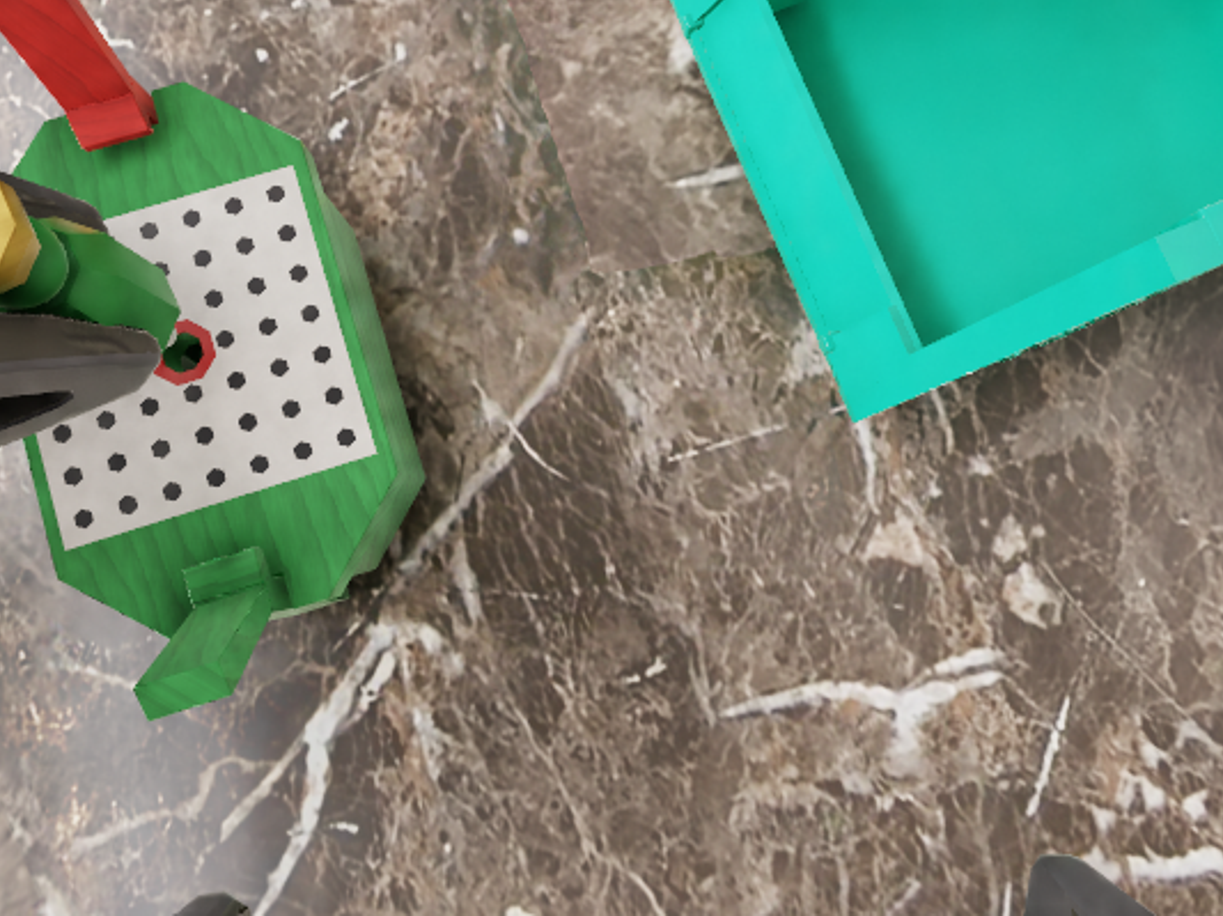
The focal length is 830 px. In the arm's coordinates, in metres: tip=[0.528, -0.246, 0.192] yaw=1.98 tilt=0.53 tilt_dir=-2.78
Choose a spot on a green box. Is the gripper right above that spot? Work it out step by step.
Green box: pixel (212, 634)
Spot straight below the gripper: (621, 712)
Offset right in the picture ≈ -0.070 m
Offset up in the picture ≈ 0.028 m
Picture right, in the arm's axes = (cos(yaw), sin(yaw)) = (cos(1.98), sin(1.98)) = (-0.398, 0.917)
Picture up, in the arm's axes = (-sin(yaw), cos(yaw)) = (-0.917, -0.398)
Move = offset right * picture right + offset up * picture up = -0.070 * (-0.398, 0.917) + 0.028 * (-0.917, -0.398) = (0.002, -0.075) m
New position = tip + move = (0.528, -0.246) + (0.002, -0.075) = (0.530, -0.321) m
Distance to move = sqrt(0.002^2 + (-0.075)^2) = 0.075 m
Lined up (within 0.02 m)? 0.075 >= 0.02, so no
